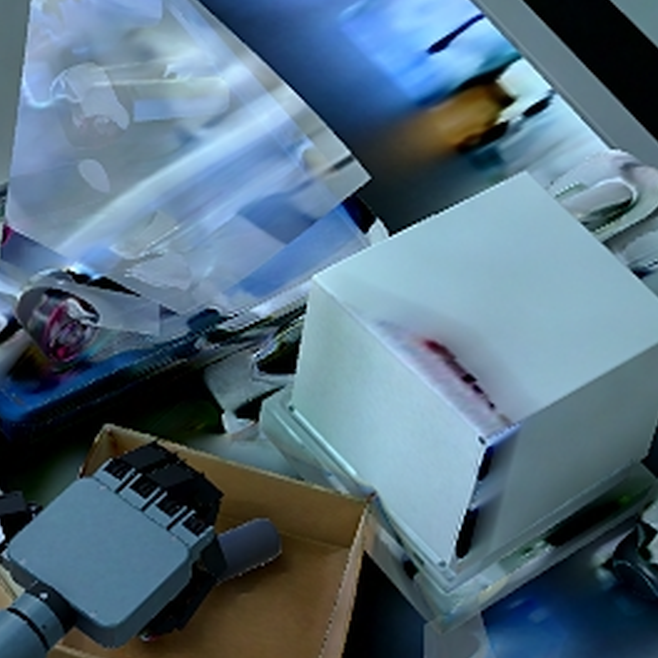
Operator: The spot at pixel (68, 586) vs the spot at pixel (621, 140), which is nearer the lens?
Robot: spot at pixel (68, 586)
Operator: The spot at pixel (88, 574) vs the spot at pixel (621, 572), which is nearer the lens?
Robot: spot at pixel (88, 574)
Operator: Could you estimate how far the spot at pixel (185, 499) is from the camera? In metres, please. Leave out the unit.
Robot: 2.51
